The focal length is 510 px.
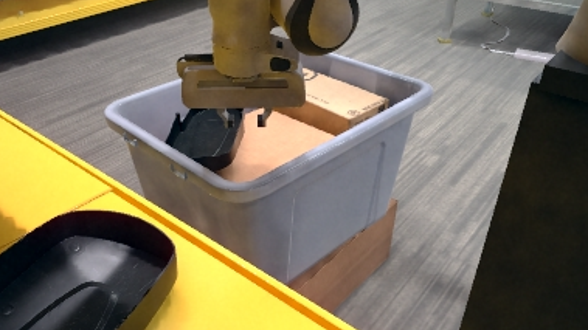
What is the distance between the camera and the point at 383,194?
3.947ft

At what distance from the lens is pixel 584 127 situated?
472 millimetres

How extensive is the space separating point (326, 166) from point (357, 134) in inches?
3.26

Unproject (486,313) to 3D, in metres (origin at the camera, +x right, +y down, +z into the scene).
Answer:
(0.231, 0.179, 0.630)

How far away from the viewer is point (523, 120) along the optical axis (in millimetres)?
502

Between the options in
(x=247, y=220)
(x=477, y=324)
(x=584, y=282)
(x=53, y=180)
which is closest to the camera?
(x=584, y=282)

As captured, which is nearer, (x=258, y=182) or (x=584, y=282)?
(x=584, y=282)

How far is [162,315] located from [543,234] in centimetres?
38.8

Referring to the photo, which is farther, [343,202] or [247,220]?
[343,202]

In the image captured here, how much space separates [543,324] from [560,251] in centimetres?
10.2

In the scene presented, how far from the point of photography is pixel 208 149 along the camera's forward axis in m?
1.039

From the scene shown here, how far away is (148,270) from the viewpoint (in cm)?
46.7

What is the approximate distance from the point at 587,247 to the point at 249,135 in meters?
0.711

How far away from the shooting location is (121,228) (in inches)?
19.22

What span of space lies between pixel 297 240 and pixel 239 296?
558mm

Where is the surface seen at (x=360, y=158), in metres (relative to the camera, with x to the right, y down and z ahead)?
(0.134, -0.013, 1.046)

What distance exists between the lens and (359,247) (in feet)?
4.077

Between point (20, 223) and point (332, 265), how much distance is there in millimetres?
750

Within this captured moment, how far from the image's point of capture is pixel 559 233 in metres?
0.529

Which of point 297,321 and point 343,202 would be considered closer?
point 297,321

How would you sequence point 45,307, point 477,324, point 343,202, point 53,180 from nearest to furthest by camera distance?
point 45,307 → point 53,180 → point 477,324 → point 343,202

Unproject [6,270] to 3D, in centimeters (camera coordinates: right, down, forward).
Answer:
(-24.8, 9.1, 43.1)

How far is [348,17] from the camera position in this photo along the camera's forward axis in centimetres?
66.8
